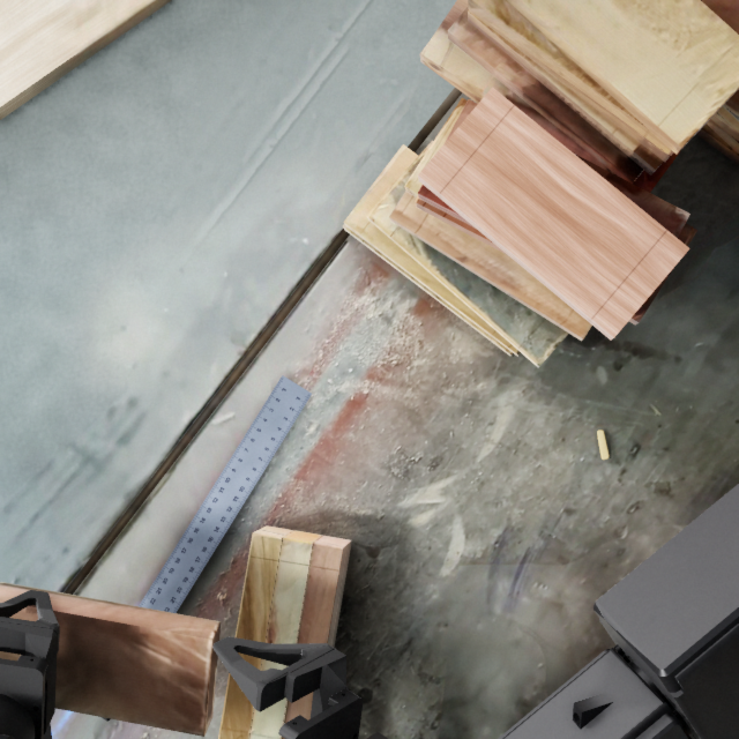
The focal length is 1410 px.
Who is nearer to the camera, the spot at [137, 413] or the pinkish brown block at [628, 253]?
pinkish brown block at [628, 253]
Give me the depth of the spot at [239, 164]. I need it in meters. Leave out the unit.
1.21
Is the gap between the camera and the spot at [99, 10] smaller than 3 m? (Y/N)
Y
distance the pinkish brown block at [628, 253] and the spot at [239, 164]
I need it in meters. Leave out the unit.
0.39
